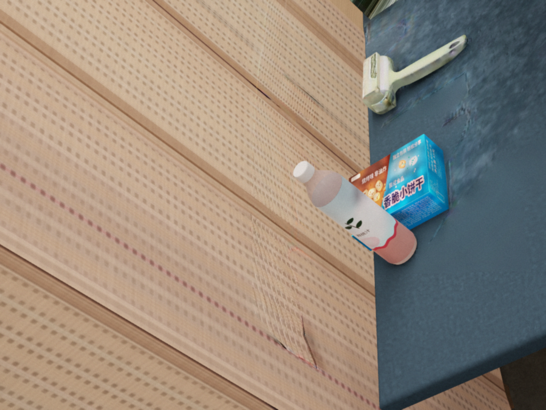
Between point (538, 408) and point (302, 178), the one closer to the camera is point (302, 178).
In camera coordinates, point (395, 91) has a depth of 1.83 m.
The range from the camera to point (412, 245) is 1.56 m.
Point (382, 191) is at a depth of 1.63 m.
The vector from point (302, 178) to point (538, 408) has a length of 0.99 m.
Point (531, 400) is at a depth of 2.16 m.
